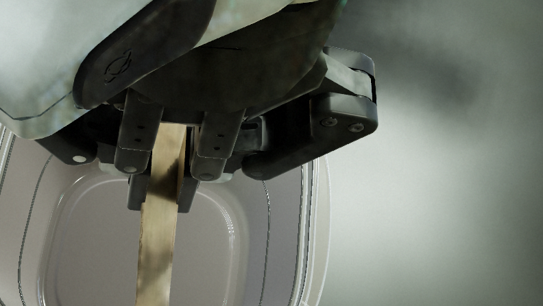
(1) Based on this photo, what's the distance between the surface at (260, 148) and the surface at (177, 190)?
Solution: 5 centimetres
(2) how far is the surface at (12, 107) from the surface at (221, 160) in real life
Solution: 17 centimetres
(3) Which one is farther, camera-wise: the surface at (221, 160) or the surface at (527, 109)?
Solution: the surface at (527, 109)
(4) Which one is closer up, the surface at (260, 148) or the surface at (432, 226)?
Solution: the surface at (260, 148)
